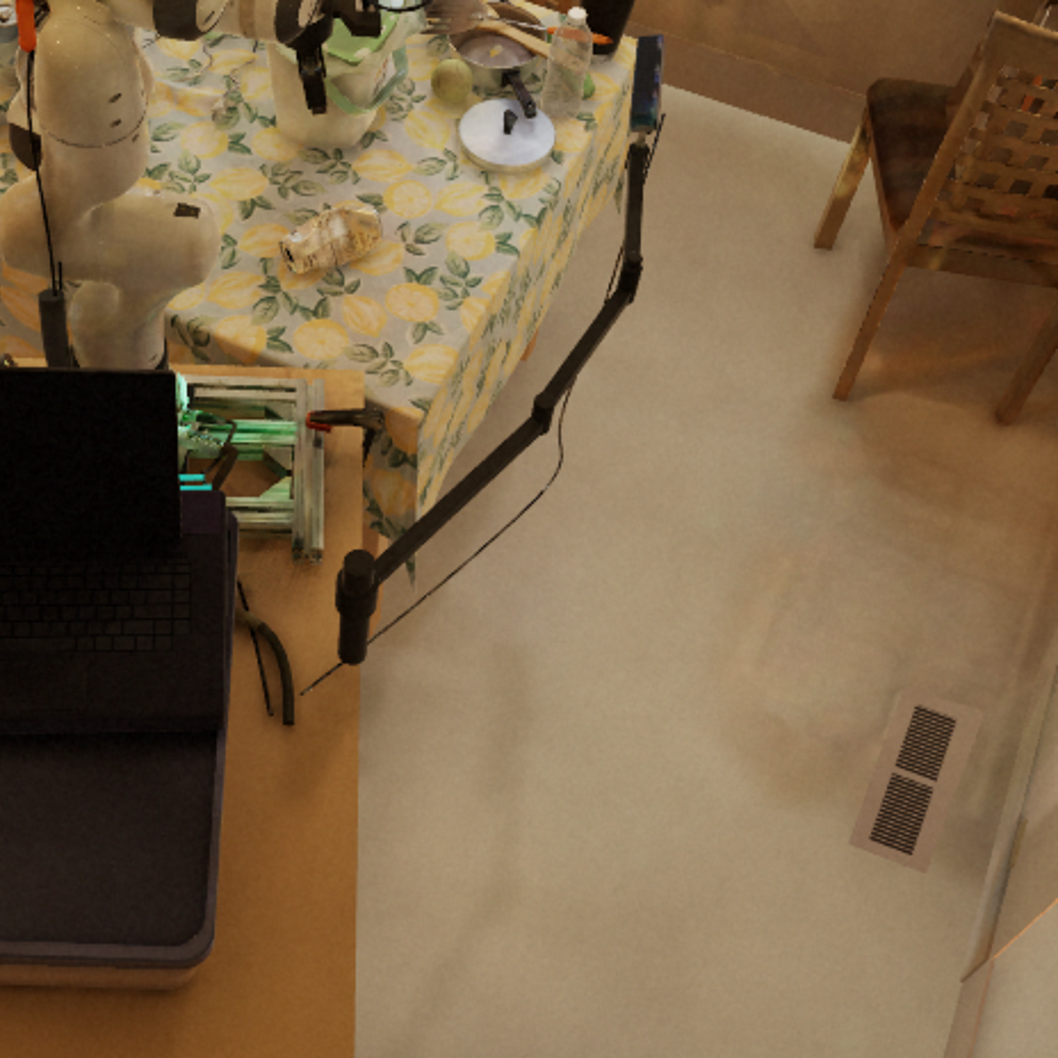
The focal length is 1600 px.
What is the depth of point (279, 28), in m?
1.907
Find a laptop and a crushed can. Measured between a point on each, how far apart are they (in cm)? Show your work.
Laptop: pixel (3, 593), depth ≈ 169.9 cm
Crushed can: pixel (359, 235), depth ≈ 233.7 cm
Gap in the image plane ≈ 63.6 cm
Depth gap = 233.7 − 169.9 = 63.8 cm
Straight-line distance = √(gap in the image plane² + depth gap²) = √(63.6² + 63.8²) = 90.1 cm
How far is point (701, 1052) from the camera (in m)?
2.490
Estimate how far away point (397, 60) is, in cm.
247.6
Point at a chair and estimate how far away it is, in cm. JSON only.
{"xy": [906, 172], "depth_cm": 295.4}
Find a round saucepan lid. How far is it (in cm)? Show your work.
Location: (493, 142)
Edges: (458, 136), (555, 136)
Size in pixels = 555 − 458 = 97 px
Physical size ≈ 15.1 cm
Depth = focal length × physical size ÷ size in pixels = 1600 × 15.1 ÷ 97 = 249.1 cm
